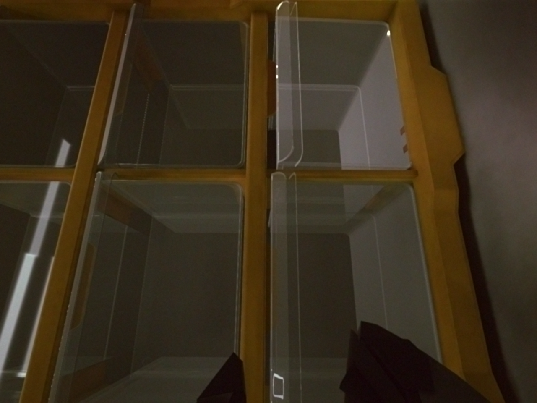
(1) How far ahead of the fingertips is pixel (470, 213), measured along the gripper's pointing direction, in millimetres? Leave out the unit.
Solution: 60
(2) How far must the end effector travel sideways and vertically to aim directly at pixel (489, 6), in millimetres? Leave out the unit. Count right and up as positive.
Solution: (+99, +146)
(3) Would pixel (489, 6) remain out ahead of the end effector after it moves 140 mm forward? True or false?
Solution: False
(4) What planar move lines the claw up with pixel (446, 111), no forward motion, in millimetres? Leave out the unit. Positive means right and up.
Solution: (+93, +99)
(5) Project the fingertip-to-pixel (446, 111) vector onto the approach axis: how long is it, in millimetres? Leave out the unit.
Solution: 80
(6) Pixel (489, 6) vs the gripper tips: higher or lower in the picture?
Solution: Higher
